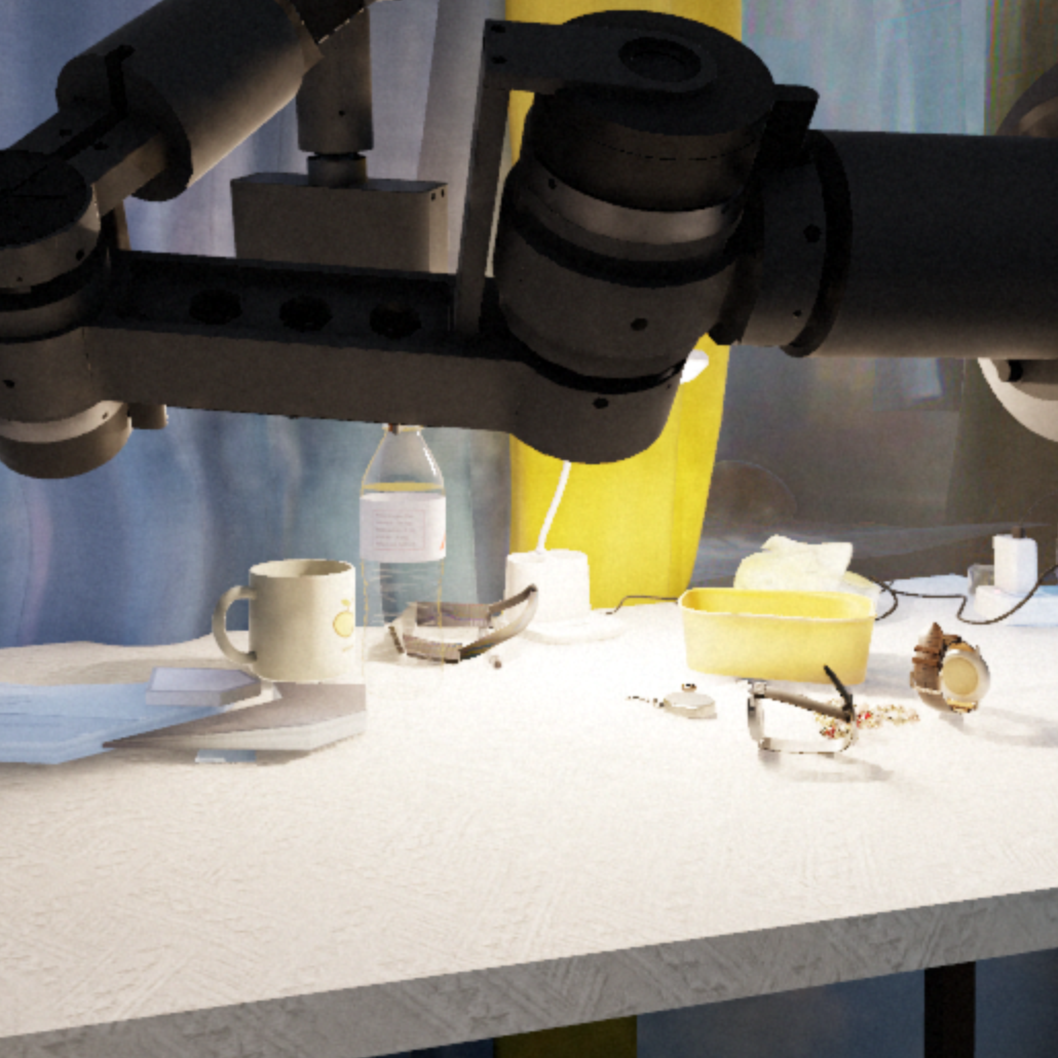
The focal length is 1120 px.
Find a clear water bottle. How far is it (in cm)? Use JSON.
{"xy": [407, 637], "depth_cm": 84.6}
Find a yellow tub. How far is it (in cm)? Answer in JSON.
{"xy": [787, 641], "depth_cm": 90.4}
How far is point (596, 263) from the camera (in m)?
0.410
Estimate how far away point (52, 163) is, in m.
0.455
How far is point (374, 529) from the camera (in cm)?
84.8
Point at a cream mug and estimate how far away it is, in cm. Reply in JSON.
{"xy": [292, 592], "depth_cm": 89.3}
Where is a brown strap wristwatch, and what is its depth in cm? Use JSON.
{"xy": [937, 668], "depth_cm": 79.7}
